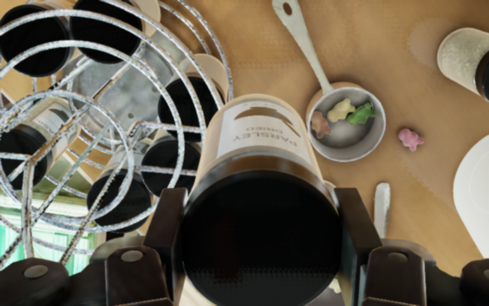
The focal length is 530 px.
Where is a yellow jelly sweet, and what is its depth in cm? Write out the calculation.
Position in the image: (342, 113)
Edge pixels: (329, 120), (350, 104)
Apparent span = √((350 − 329)² + (120 − 104)²) = 26 px
Physical span ≈ 2.2 cm
Depth = focal length × physical span ÷ apparent span = 530 × 2.2 ÷ 26 = 44.8 cm
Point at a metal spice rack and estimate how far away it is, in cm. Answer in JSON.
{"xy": [120, 106], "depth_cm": 43.6}
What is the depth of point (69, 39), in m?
0.325
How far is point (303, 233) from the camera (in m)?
0.139
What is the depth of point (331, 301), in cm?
51.8
